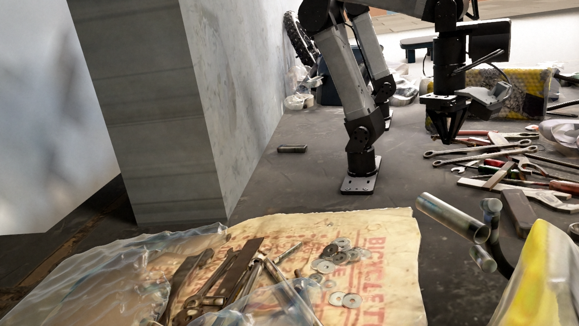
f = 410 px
depth of the green screwdriver @ (491,171) (millimetres)	843
the red screwdriver @ (572,189) camera depth (millimetres)	726
Distance (the red screwdriver @ (572,189), the dark brown block @ (520,215)) (millimetres)	149
the clear bag @ (102,293)–the green screwdriver @ (491,171) distance (millimetres)	754
the clear bag @ (102,293) z-depth (millimetres)	587
distant one of pixel (121,217), pixel (218,170)	pixel (121,217)
